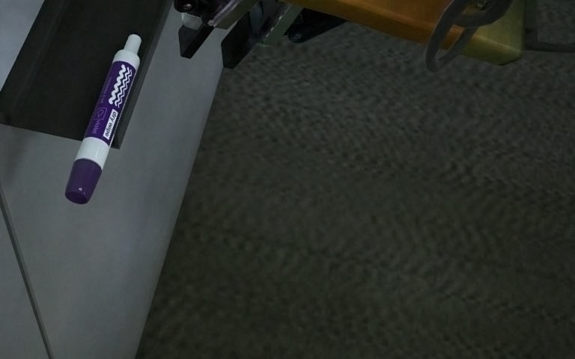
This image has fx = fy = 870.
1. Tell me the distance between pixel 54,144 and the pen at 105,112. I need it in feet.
0.5 ft.
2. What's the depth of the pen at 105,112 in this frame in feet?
1.8 ft.
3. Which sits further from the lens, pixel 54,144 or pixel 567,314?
Pixel 567,314.
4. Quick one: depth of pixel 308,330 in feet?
4.8 ft.
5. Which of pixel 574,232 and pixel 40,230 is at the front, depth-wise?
Pixel 40,230.
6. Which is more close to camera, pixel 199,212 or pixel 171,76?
Pixel 171,76.
